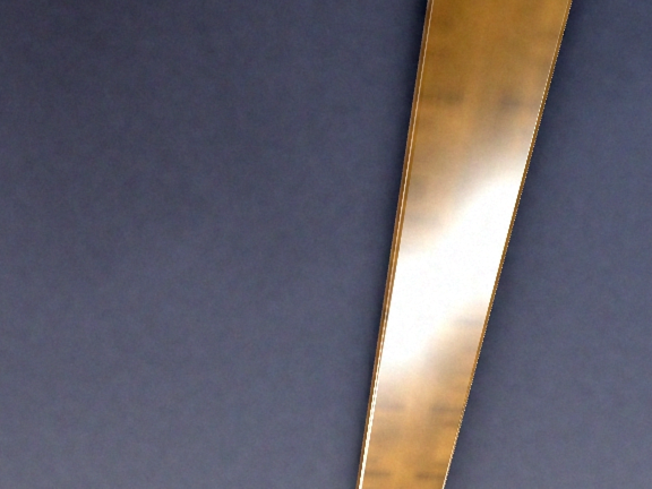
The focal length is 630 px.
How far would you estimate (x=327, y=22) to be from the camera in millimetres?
108

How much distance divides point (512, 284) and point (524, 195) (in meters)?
0.022

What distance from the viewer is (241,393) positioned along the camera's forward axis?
0.512 feet

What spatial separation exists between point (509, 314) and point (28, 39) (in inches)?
4.31

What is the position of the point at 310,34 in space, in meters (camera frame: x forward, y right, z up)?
(0.110, -0.003, 0.036)

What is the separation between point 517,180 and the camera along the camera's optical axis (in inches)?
4.62

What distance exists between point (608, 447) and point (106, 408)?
12.9cm

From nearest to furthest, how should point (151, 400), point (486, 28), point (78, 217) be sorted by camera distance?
point (486, 28) → point (78, 217) → point (151, 400)

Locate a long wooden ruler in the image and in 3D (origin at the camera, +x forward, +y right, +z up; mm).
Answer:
[478,91], at (108, 26, 27)

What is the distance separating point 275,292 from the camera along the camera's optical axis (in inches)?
5.49

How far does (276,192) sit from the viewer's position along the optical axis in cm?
12.6

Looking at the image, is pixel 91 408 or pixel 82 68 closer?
pixel 82 68

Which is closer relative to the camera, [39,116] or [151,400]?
[39,116]

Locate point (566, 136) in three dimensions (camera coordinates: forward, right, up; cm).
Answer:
(11.8, 4.6, 2.1)

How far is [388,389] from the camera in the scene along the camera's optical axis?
14.7 centimetres

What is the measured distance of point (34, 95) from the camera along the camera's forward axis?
0.386 feet

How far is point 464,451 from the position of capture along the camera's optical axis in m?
0.165

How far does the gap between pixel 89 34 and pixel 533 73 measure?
76mm
